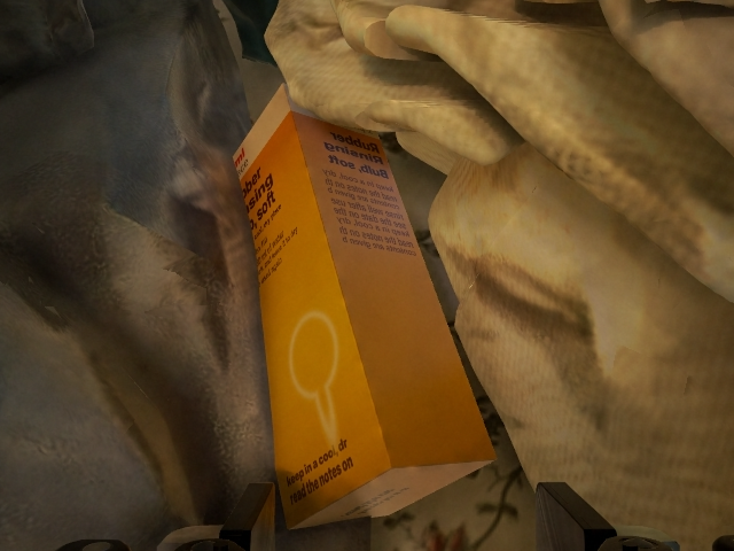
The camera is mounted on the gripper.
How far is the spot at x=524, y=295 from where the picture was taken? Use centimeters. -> 19.1 cm
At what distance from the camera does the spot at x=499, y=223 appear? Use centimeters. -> 19.4 cm
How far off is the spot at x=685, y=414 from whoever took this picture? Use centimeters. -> 15.5 cm
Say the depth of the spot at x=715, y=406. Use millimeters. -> 148 mm
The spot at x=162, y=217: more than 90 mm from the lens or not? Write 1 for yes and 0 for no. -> 1
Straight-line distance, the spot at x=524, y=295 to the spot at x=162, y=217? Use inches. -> 4.2 in
